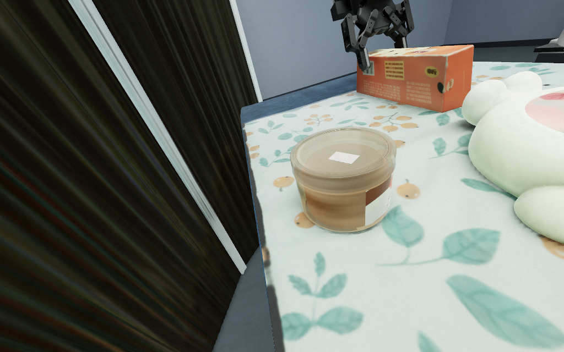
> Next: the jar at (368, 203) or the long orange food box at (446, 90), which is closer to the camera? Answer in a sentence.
The jar sits closer.
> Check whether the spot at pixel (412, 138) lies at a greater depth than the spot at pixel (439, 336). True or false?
True
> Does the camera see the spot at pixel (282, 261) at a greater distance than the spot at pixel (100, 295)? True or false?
False
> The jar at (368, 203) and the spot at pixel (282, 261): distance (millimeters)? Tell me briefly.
~83mm
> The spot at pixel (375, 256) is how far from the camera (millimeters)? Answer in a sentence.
It's 148mm away.
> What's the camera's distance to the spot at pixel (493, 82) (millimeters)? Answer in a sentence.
The depth is 225mm.
